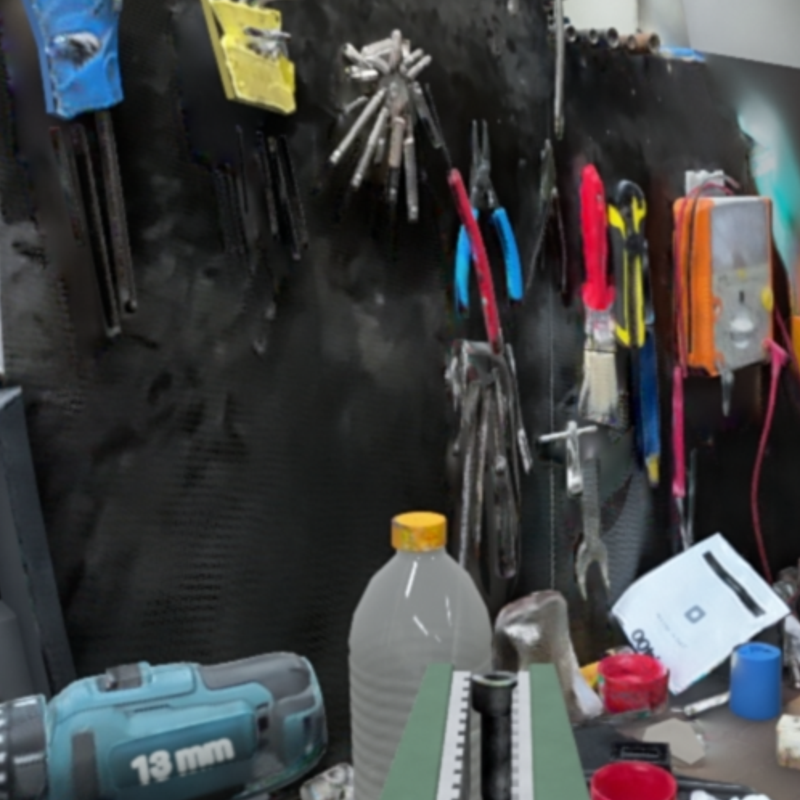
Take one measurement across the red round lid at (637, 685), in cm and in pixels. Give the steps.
Actual size ≈ 5.4 cm
Endpoints: (597, 685), (667, 685)
Size in pixels = 667 − 597 = 70 px
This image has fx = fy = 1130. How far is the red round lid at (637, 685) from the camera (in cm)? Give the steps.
Depth = focal length × actual size ÷ size in pixels = 1130 × 5.4 ÷ 70 = 87.2 cm
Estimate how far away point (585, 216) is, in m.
0.902
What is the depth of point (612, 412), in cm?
91.5
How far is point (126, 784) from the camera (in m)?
0.418
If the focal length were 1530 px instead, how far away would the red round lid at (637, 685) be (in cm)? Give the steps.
Depth = focal length × actual size ÷ size in pixels = 1530 × 5.4 ÷ 70 = 118.0 cm
